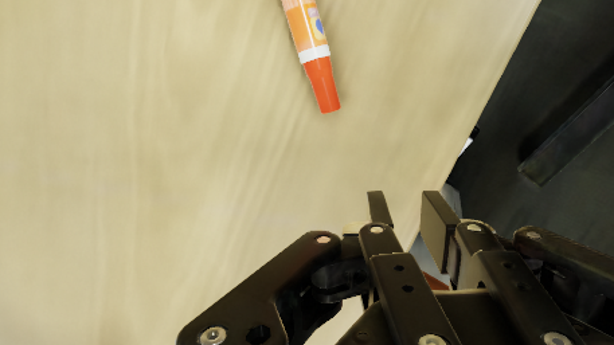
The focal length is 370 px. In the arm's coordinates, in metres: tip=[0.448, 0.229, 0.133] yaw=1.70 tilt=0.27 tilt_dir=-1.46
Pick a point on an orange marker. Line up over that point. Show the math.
Orange marker: at (301, 8)
Spot straight below the gripper: (408, 179)
Error right in the image ~ -0.054 m
Error up in the image ~ 0.088 m
Image right, in the arm's axes = (cos(yaw), sin(yaw)) = (cos(1.70), sin(1.70)) = (-0.129, 0.992)
Image up, in the arm's axes = (-sin(yaw), cos(yaw)) = (-0.992, -0.129)
Move = error right * image right + error up * image up = -0.054 * (-0.129, 0.992) + 0.088 * (-0.992, -0.129) = (-0.080, -0.065) m
New position = tip + move = (0.448, 0.229) + (-0.080, -0.065) = (0.368, 0.164) m
Distance to move = sqrt((-0.080)**2 + (-0.065)**2) = 0.103 m
Lined up before moving (within 0.02 m)? 0.103 >= 0.02, so no
